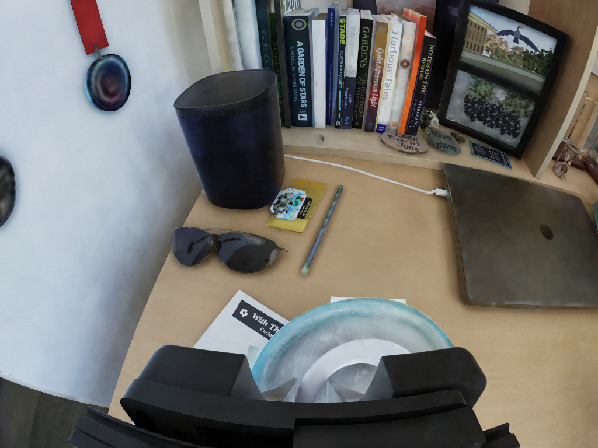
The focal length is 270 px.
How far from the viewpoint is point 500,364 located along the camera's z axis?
0.211m

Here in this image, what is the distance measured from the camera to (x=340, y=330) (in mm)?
187

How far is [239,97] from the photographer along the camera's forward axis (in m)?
0.261

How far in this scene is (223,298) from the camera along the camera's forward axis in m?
0.289

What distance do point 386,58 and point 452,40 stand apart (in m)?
0.219

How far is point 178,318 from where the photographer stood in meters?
0.272

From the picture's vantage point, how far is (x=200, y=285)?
300 mm

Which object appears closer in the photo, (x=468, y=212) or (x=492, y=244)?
(x=492, y=244)

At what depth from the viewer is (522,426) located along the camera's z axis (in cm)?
15.7

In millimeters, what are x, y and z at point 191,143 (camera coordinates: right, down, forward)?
(-129, -96, 295)

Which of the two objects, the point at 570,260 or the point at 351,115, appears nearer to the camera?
the point at 570,260

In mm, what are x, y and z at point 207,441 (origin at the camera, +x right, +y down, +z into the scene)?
(-17, 40, 35)

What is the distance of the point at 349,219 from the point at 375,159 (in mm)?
140

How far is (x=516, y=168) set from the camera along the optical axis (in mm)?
394

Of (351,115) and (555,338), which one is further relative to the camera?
(351,115)

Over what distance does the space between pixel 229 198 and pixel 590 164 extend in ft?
2.802

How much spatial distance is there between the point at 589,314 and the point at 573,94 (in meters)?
0.350
